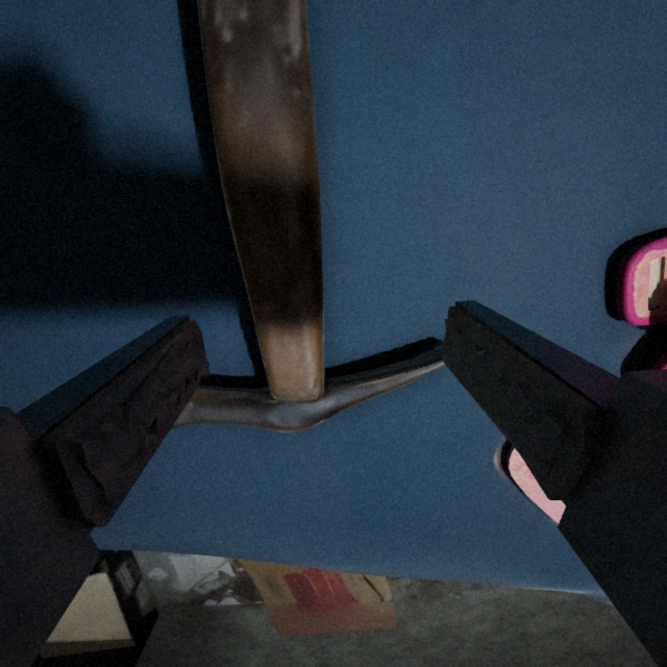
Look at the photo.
whats the distance to point <643, 46> from the gripper fingers
Tell me briefly.
6.3 inches away.
whats the distance to the hammer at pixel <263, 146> from the gripper fingers
Tell me briefly.
2.7 inches away.
whats the distance to point <243, 263> from the gripper fingers
Tell me briefly.
2.3 inches away.
whats the distance to point <351, 564> from the gripper fingers
Tell me briefly.
8.7 inches away.
